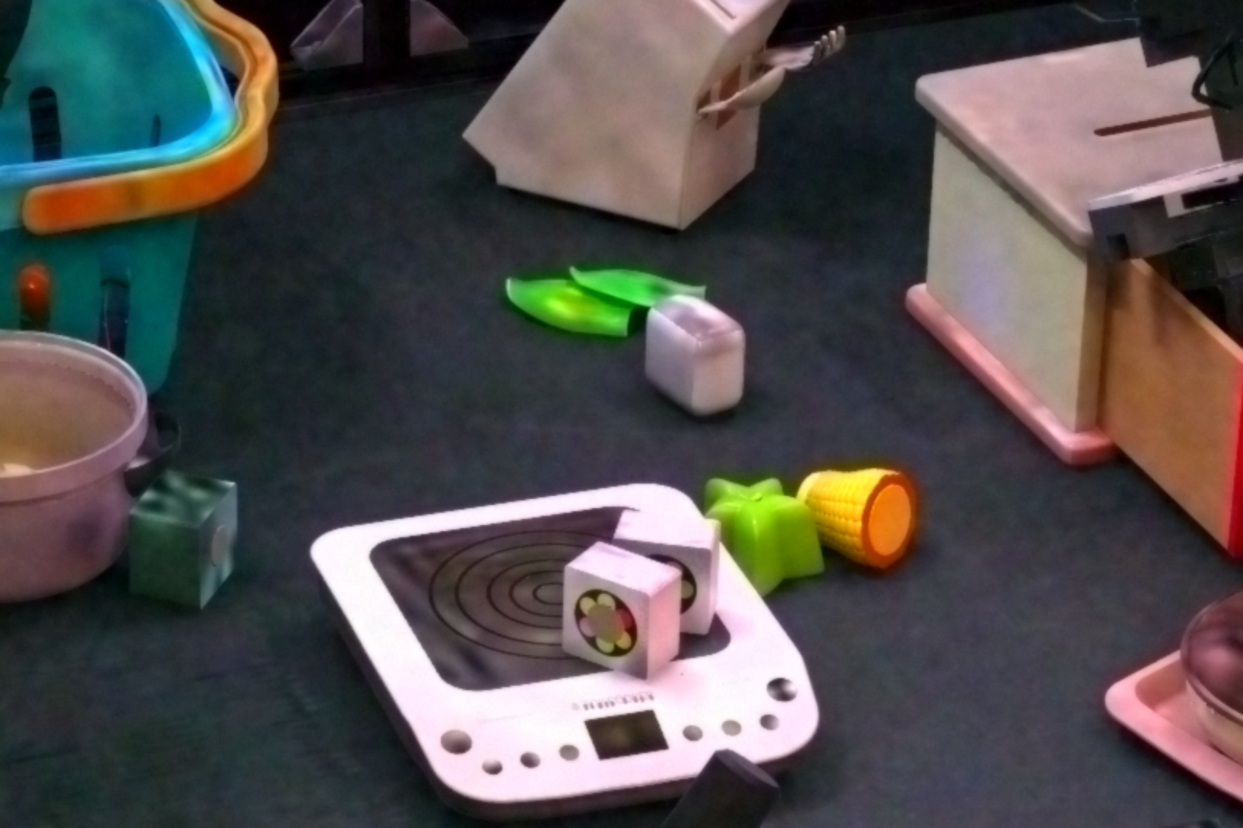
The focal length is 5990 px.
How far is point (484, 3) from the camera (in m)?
2.70
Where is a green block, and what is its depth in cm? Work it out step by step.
Pixel: (172, 522)
Opposite edges: (182, 473), (182, 604)
Apparent size = 604 − 473 = 131 px
True size ≈ 5.2 cm
Distance = focal length × true size ÷ apparent size = 5990 × 5.2 ÷ 131 = 237.8 cm
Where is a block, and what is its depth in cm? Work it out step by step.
Pixel: (637, 600)
Opposite edges: (563, 590), (679, 630)
Apparent size = √((679 − 563)² + (630 − 590)²) = 123 px
True size ≈ 4.5 cm
Distance = focal length × true size ÷ apparent size = 5990 × 4.5 ÷ 123 = 219.1 cm
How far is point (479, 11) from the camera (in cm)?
269.9
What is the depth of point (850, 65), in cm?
272.8
